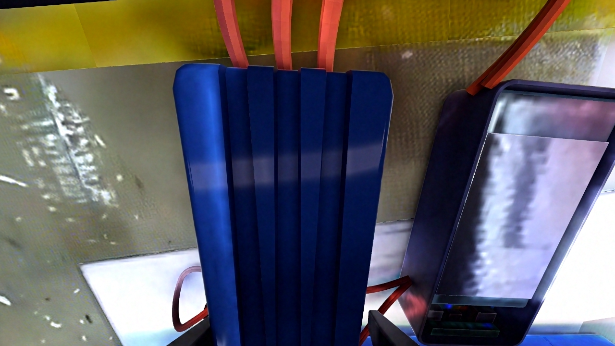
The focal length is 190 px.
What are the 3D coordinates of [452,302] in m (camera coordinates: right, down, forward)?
(0.086, 0.076, 0.110)

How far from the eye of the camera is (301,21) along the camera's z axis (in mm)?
95

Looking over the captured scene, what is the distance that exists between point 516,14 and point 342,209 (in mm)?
138

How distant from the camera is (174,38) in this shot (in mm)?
96

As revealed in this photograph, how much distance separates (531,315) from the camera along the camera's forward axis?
0.11 metres

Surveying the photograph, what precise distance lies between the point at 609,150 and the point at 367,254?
0.411ft

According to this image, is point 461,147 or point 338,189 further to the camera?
point 461,147

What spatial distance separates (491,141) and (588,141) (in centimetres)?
4.5

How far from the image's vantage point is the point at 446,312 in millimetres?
128

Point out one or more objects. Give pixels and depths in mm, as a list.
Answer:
- open black power bank [493, 283]: 106 mm

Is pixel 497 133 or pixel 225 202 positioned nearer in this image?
pixel 225 202

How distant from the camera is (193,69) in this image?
0.164 ft

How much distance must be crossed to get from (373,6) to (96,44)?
0.466ft

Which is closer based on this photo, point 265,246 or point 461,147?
point 265,246

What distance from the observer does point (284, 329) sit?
8.2cm

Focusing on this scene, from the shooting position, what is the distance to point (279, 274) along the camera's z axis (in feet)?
0.24

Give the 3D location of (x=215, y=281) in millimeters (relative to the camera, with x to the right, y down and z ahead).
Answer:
(-34, 40, 69)

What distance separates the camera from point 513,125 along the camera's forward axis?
0.08 metres
